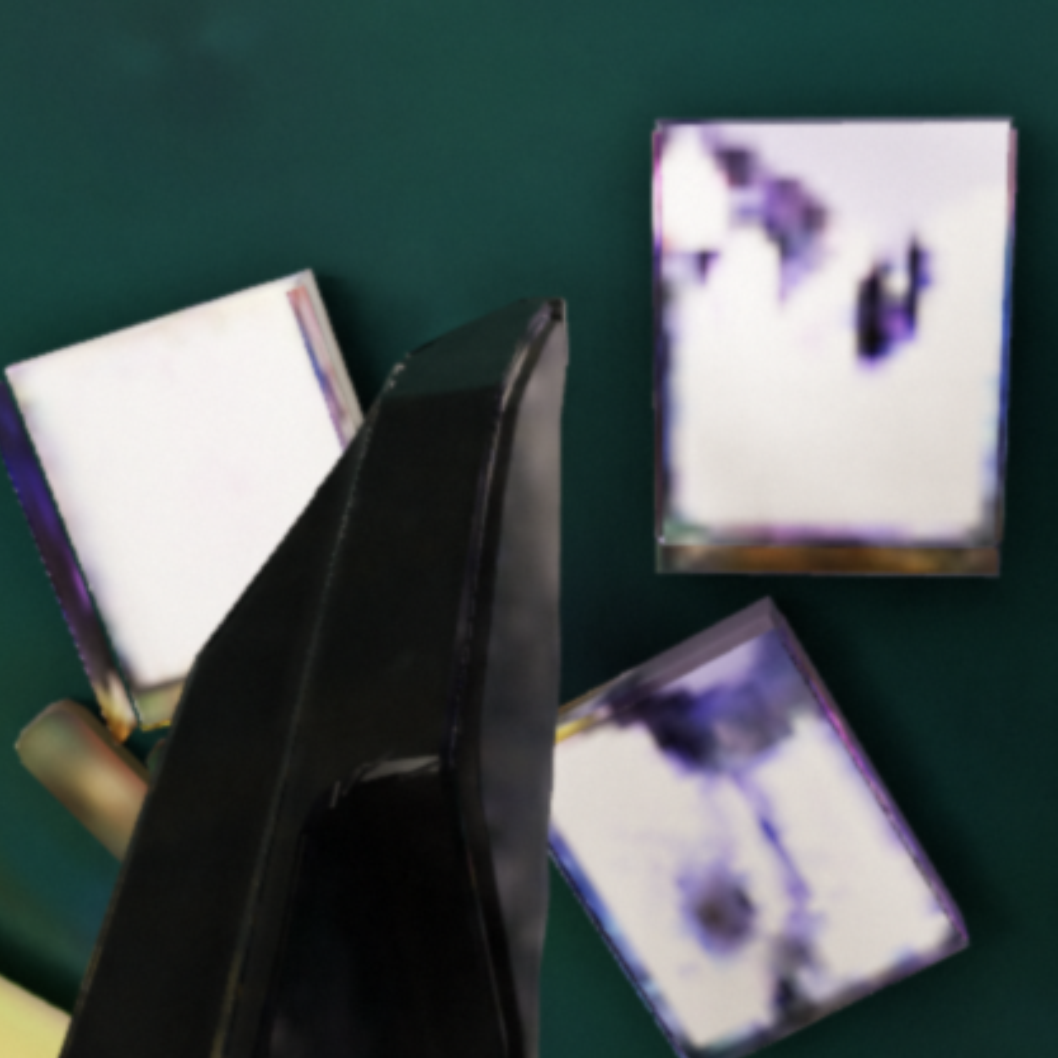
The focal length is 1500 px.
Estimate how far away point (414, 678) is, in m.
0.062
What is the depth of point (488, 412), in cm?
7.7
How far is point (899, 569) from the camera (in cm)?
11.9
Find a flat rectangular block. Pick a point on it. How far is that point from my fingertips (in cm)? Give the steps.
Where the fingertips would meet: at (819, 308), depth ≈ 10.8 cm
Flat rectangular block: at (655, 803), depth ≈ 12.4 cm
Ahead = object depth − fingertip depth = 12.4 − 10.8 = 1.6 cm
Right of the fingertips ≈ -1.1 cm
Down from the fingertips ≈ 4.0 cm
Straight-line distance = √(ahead² + right² + down²) = √(1.6² + (-1.1)² + 4.0²) = 4.4 cm
